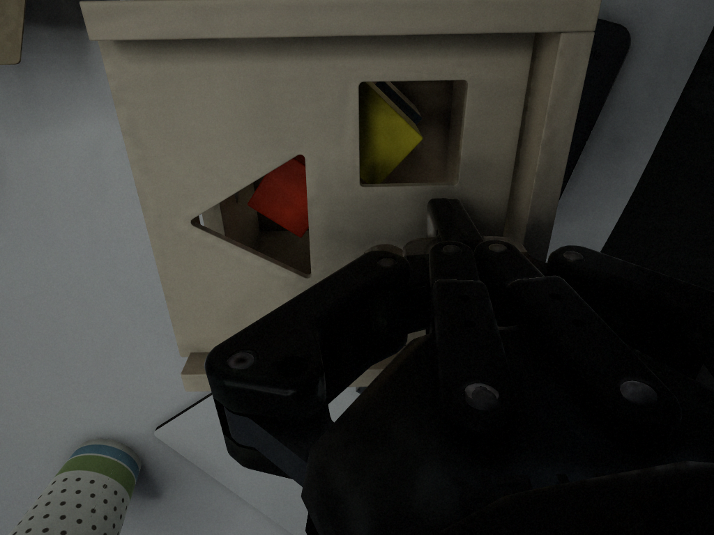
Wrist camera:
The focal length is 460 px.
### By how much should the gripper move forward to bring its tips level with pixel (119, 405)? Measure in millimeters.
approximately 124 mm

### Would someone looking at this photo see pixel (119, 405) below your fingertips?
yes

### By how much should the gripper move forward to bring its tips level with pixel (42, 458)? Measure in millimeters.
approximately 122 mm

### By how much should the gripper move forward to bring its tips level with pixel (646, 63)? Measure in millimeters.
approximately 131 mm

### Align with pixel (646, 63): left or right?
right

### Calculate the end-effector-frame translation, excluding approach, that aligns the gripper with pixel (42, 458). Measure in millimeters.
319 mm to the left / 292 mm down

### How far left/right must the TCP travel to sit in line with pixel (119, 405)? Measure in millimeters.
232 mm to the left

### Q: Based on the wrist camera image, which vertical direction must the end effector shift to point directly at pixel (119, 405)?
down

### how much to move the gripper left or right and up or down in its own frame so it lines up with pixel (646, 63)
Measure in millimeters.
137 mm to the right / 39 mm up

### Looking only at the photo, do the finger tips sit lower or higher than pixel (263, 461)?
higher

